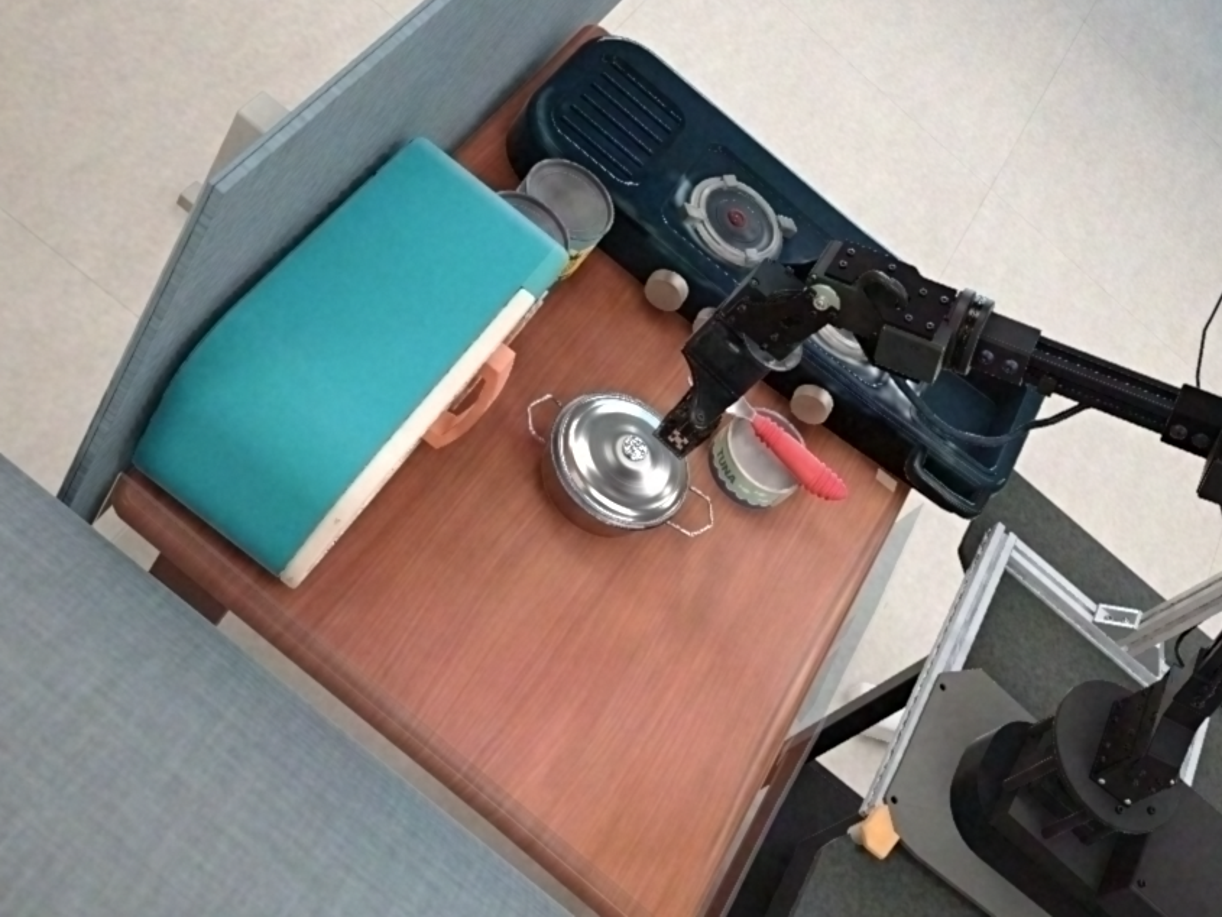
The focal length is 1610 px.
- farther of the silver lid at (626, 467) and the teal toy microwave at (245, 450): the silver lid
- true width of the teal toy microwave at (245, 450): 24.1 cm
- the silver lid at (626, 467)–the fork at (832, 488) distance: 16.1 cm
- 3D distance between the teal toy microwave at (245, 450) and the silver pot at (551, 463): 24.7 cm
